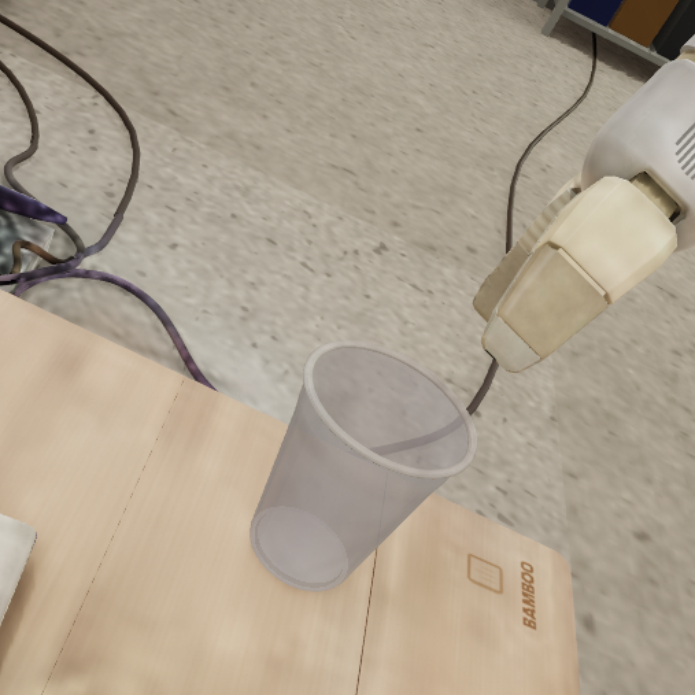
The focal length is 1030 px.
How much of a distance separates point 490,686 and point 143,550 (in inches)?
8.75

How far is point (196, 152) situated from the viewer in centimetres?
199.7

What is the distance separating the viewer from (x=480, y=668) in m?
0.619

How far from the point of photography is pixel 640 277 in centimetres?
50.3

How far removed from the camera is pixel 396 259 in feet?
6.634

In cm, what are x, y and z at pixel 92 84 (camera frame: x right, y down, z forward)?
(-50.0, -51.6, 200.7)

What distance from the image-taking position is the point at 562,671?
0.650 metres

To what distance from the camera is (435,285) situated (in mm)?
2009

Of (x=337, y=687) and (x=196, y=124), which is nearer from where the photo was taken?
(x=337, y=687)

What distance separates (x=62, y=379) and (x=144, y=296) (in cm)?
90.1

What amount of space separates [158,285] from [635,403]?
958 mm

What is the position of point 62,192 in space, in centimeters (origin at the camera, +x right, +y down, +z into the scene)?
(-47.0, -25.6, 167.8)

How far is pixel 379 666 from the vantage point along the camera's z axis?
0.583 meters

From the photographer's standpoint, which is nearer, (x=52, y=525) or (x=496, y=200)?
(x=52, y=525)

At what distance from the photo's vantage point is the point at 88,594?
20.88 inches

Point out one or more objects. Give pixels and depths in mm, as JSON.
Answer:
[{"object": "translucent cup", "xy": [314, 498], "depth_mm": 553}]

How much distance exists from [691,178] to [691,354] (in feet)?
6.208

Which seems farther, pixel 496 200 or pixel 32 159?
pixel 496 200
